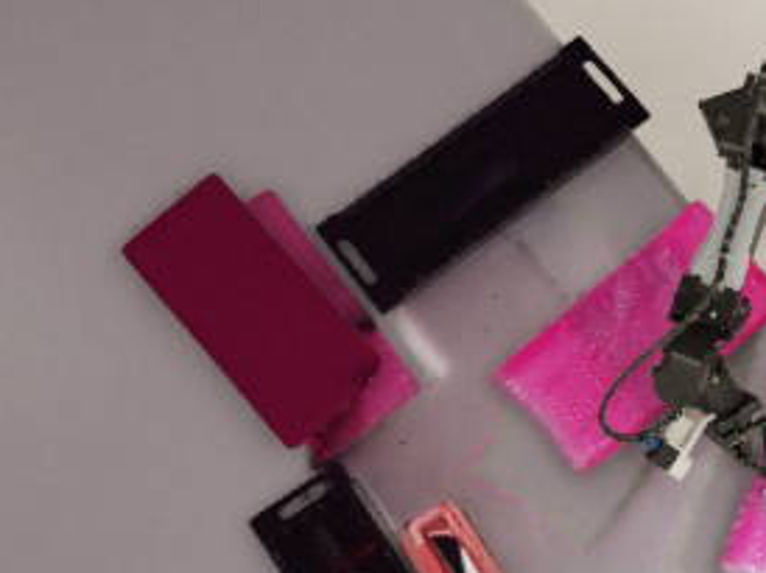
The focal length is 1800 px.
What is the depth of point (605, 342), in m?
2.341
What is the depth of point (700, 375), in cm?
212.9
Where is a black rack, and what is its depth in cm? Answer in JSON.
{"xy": [429, 205], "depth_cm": 245.2}
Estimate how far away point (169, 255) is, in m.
2.440
